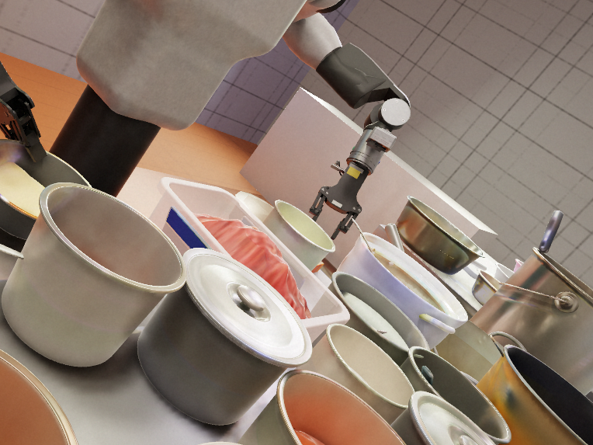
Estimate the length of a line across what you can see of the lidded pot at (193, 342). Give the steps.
Real size: about 12.0 cm
Edge pixels: (147, 322), (257, 400)
Apparent size = sqrt((257 - 147)^2 + (400 - 322)^2) = 135 px
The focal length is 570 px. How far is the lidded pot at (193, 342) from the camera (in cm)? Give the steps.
Depth = focal length * real size / apparent size = 570 * 12.0 / 135 = 50.7 cm
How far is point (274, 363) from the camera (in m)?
0.47
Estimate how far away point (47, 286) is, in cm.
43.0
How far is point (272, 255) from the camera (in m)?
0.67
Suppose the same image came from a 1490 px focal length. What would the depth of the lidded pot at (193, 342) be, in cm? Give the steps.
Depth = focal length * real size / apparent size = 1490 * 12.0 / 135 = 132.4 cm
